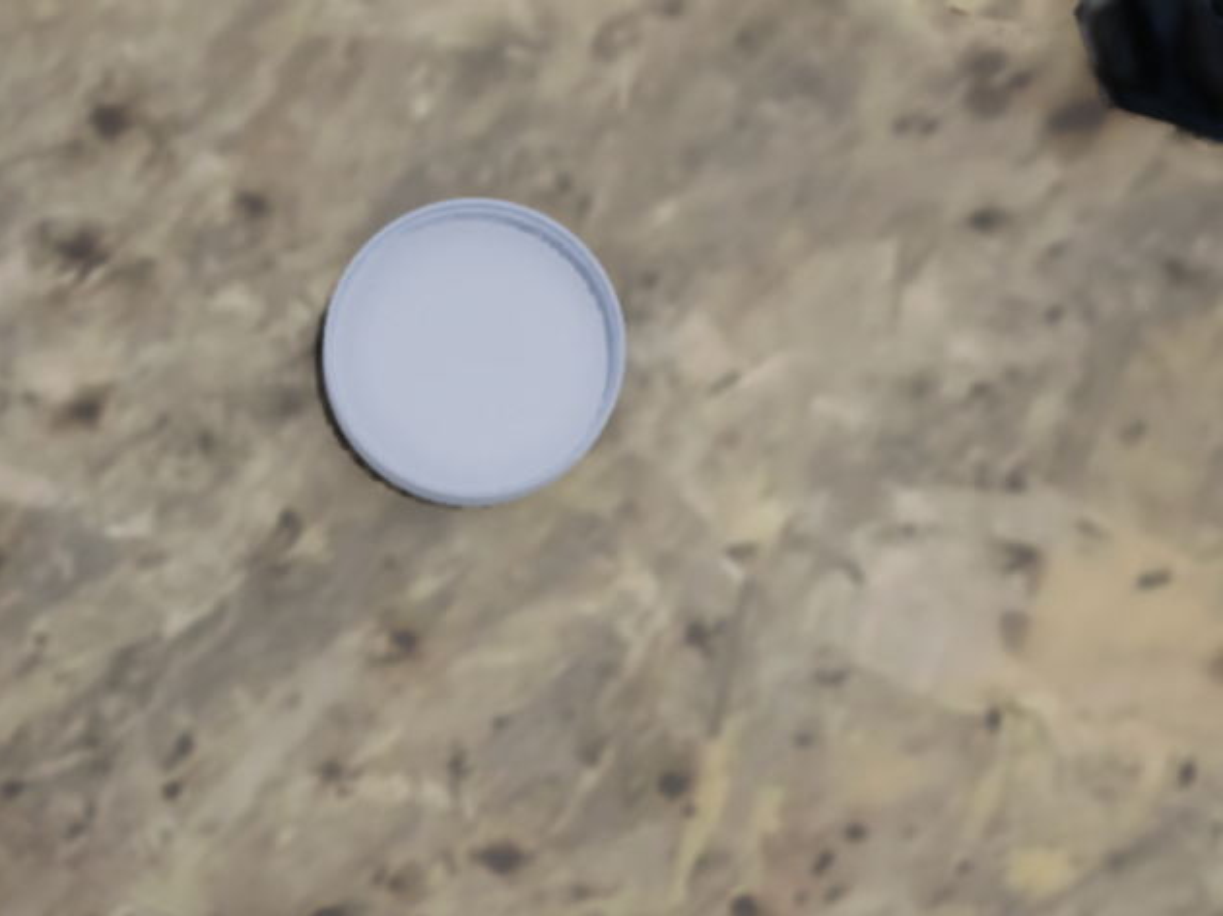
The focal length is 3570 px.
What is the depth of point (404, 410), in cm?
81.2
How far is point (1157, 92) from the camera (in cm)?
83.0
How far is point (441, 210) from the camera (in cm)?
81.3
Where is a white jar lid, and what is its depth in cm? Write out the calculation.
Pixel: (492, 379)
Opposite edges: (473, 197), (473, 506)
Apparent size = 506 − 197 = 309 px
Real size ≈ 7.2 cm
Distance = focal length × real size / apparent size = 3570 × 7.2 / 309 = 83.2 cm
